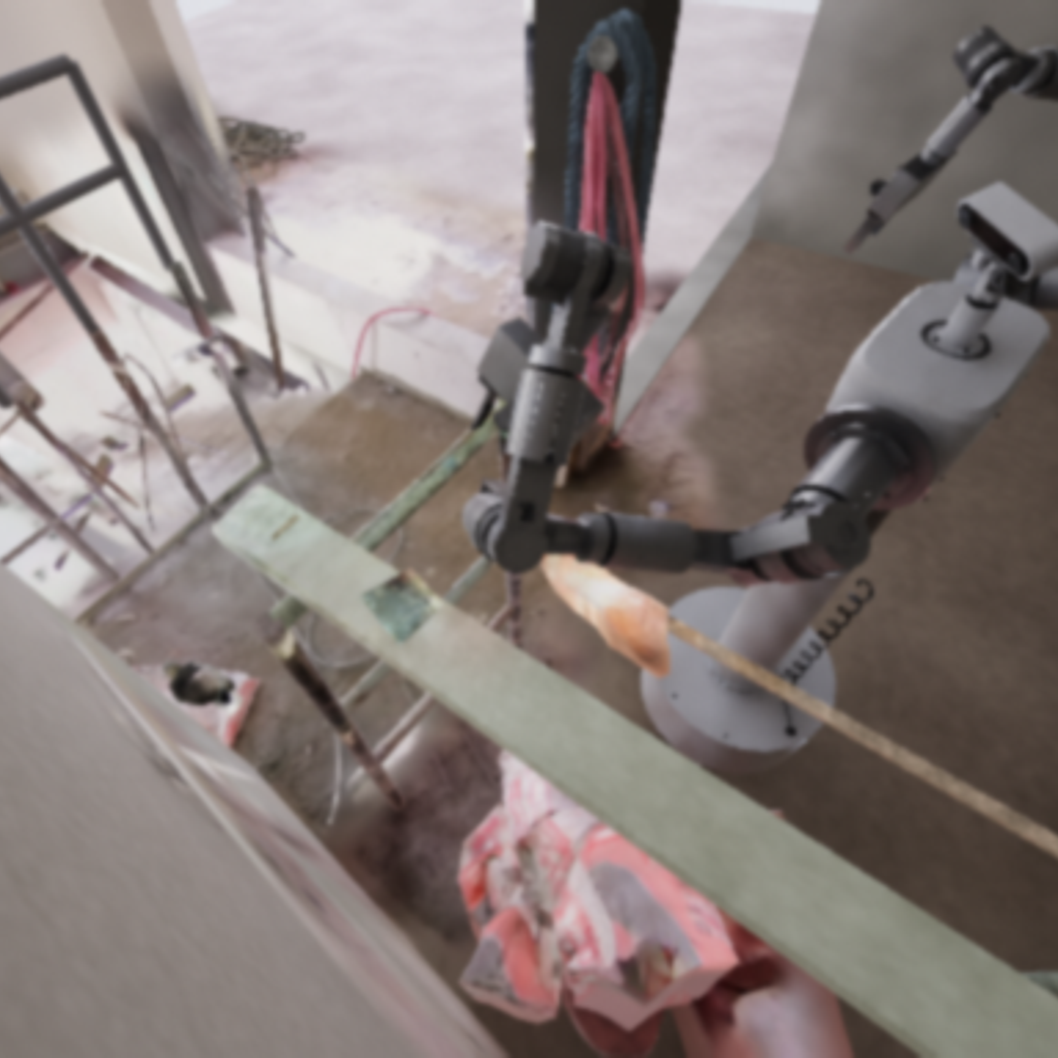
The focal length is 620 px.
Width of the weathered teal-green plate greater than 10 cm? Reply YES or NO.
NO
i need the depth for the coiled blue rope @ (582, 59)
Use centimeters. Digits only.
140
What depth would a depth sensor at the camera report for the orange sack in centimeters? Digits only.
138
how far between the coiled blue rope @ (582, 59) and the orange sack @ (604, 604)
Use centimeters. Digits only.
124
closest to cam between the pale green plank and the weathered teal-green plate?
pale green plank
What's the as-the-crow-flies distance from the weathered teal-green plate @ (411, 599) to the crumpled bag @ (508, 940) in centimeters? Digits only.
77
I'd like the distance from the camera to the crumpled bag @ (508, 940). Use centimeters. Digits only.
119
